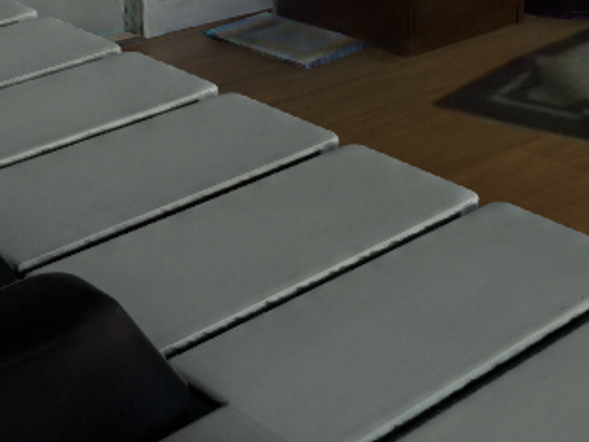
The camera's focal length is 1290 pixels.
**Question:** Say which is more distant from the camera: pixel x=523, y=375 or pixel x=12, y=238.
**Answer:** pixel x=12, y=238

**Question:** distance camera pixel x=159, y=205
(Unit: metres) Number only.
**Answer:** 0.149

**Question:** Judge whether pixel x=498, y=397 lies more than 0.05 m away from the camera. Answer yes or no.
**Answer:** yes

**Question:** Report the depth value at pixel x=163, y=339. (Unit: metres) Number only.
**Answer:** 0.124

